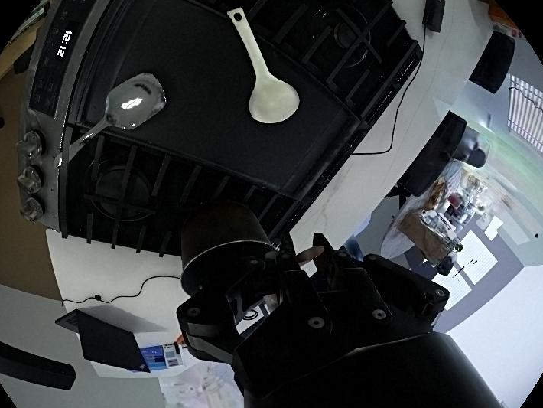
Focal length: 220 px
lateral delta fingertips to the silver serving spoon at (136, 94)
I need it in meters. -> 0.207 m left
Relative to where the hand is now, is the ladle at (267, 96) left or right? -> left
The ladle at (267, 96) relative to the end effector axis, up/down, as seen from the wrist camera (meters)? -> 0.162 m up
Suppose you drive the end effector forward by 0.06 m. Would you still come up short of the silver serving spoon at (136, 94)? Reply YES or NO. -> YES
From the tips of the fingers, how far forward along the approach axis is the ladle at (267, 96) (meters)? -> 0.205 m
